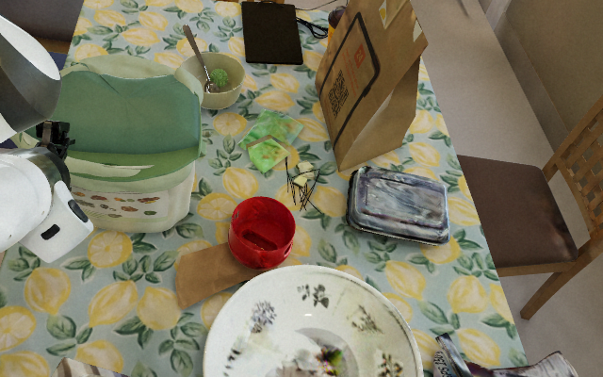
> Do you think the chair at (526,212) or the brown paper bag at (372,64) is closer to the camera?
The brown paper bag
> Is it the dark tablet at (272,45) or the pale green bag at (151,70) that's closer to the camera?
The pale green bag
> Please determine how far apart the red cup at (261,237) and the chair at (526,212) are. (in m)
0.923 meters
